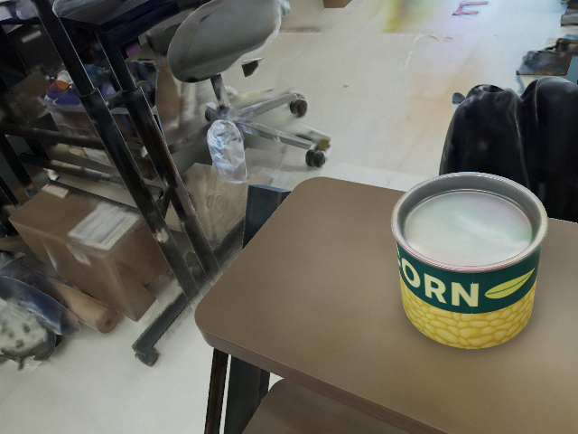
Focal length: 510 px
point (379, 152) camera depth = 1797 millimetres
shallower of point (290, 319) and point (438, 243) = point (438, 243)
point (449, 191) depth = 255 millimetres
